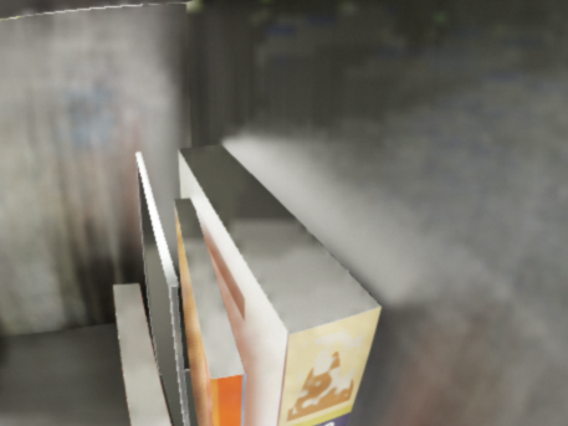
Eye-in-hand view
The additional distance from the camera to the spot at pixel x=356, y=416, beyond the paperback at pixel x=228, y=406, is 0.023 m.
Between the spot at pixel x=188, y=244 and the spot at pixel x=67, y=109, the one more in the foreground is the spot at pixel x=188, y=244.
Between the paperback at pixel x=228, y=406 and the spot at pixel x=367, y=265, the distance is 0.068 m.
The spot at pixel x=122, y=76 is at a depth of 0.316 m.
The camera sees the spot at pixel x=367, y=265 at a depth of 0.131 m.
